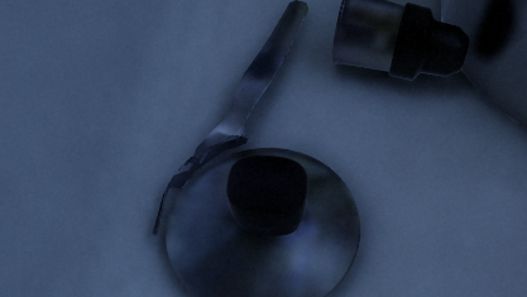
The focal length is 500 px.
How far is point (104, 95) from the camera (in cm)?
19.1
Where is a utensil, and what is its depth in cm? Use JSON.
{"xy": [224, 138], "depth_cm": 22.0}
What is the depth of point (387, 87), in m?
0.25
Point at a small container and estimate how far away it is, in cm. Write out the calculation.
Position in the image: (377, 29)
Opposite edges: (336, 24), (467, 52)
Size in the image = sqrt((467 - 336)**2 + (52 - 24)**2) = 134 px
True size ~ 6.2 cm
Depth = focal length * true size / size in the image = 500 * 6.2 / 134 = 23.1 cm
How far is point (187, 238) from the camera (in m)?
0.19
